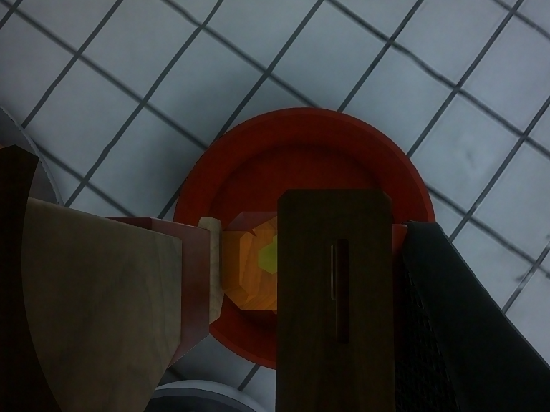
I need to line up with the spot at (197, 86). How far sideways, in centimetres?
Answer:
Left: 3.7 centimetres
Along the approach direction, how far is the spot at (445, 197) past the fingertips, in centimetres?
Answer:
Approx. 16.7 centimetres
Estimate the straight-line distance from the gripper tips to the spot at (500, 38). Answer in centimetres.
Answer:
Approx. 25.7 centimetres
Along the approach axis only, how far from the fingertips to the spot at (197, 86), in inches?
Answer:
Approx. 8.1 inches
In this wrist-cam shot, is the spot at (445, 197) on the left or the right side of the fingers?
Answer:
Right
